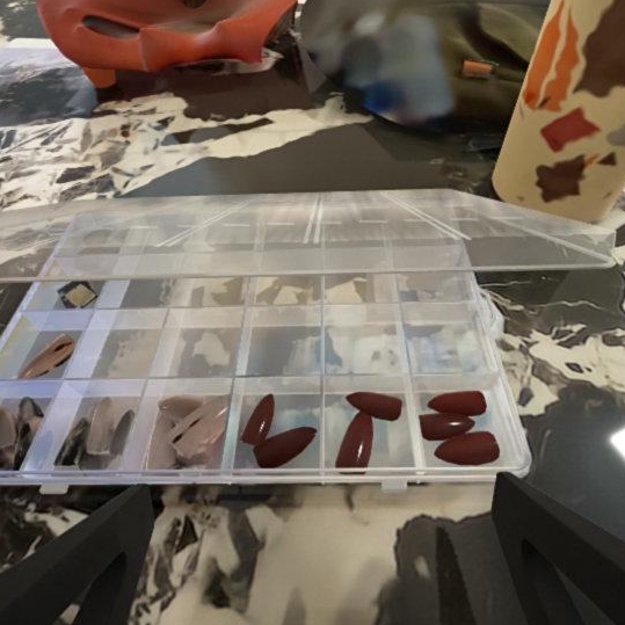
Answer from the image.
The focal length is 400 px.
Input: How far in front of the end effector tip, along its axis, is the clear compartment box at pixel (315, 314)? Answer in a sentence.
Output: The gripper's remaining advance to be level with the clear compartment box at pixel (315, 314) is 3.2 in.
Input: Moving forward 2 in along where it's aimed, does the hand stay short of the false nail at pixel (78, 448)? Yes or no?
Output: No
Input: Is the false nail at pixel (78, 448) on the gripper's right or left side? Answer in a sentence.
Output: Horizontally, the false nail at pixel (78, 448) is offset from the gripper to the left.
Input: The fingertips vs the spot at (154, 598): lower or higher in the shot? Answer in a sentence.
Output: The fingertips are higher in the shot.
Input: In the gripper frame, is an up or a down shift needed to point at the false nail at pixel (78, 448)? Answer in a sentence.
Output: In the gripper frame, the vertical direction toward the false nail at pixel (78, 448) is down.
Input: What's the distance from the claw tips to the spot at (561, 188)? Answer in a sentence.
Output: The Euclidean distance from the gripper fingertips to the spot at (561, 188) is 7.3 in.
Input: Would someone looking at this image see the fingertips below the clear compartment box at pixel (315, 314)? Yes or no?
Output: Yes.
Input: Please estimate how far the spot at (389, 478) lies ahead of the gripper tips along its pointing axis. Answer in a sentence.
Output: The forward offset of the spot at (389, 478) from the gripper's fingertips along the approach axis is 0.8 in.
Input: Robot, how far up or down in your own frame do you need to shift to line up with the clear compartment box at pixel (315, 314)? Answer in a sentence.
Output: Aligning the fingers with the clear compartment box at pixel (315, 314), as seen in the wrist camera, takes a vertical move of 0.8 in up.
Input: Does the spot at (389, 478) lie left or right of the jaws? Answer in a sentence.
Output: Measured against the claw, the spot at (389, 478) lies right.
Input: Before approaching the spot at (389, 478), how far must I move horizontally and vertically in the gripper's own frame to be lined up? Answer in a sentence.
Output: To center the spot at (389, 478) on the tool axis, the gripper moves 0.8 in right and 0.5 in down.
